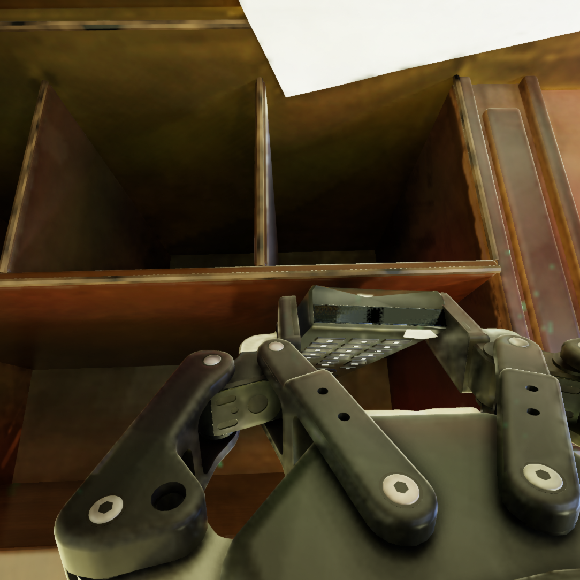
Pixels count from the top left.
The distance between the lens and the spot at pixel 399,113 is 255 millimeters.
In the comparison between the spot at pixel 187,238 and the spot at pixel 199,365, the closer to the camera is the spot at pixel 199,365.
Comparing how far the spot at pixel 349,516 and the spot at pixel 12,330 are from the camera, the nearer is the spot at pixel 349,516.
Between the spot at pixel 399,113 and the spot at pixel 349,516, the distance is 242 millimeters.
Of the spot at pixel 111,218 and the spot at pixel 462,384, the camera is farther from the spot at pixel 111,218.
